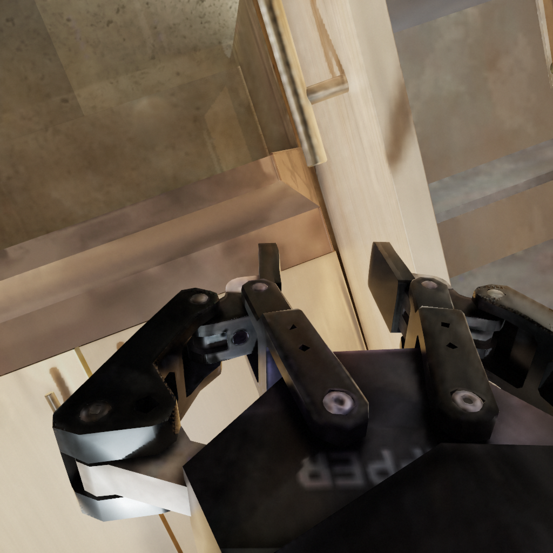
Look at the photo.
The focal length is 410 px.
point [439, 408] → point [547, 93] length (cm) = 115
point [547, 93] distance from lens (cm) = 94
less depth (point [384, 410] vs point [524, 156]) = point [384, 410]
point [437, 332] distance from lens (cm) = 10
